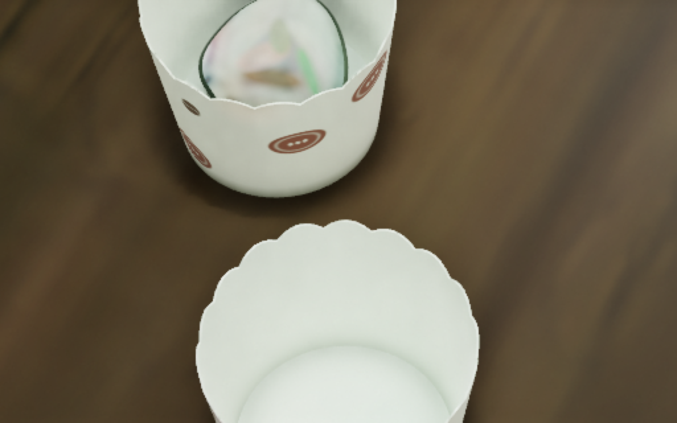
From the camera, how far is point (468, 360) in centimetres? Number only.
58.5
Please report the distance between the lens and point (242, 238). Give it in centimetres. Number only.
64.6
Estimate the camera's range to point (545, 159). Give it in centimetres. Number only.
65.5
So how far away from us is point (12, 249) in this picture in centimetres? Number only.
64.7
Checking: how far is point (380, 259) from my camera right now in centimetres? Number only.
59.7
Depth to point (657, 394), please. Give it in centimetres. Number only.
61.6
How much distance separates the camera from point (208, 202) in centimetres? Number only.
65.2
